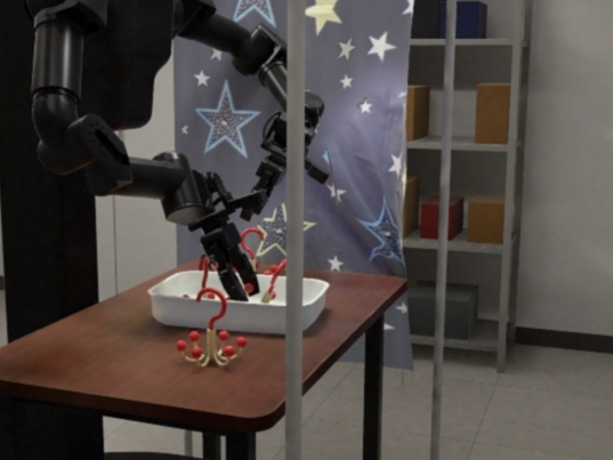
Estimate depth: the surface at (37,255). 2.01m
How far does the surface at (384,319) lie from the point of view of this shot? 2.34m
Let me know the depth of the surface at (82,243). 2.07m
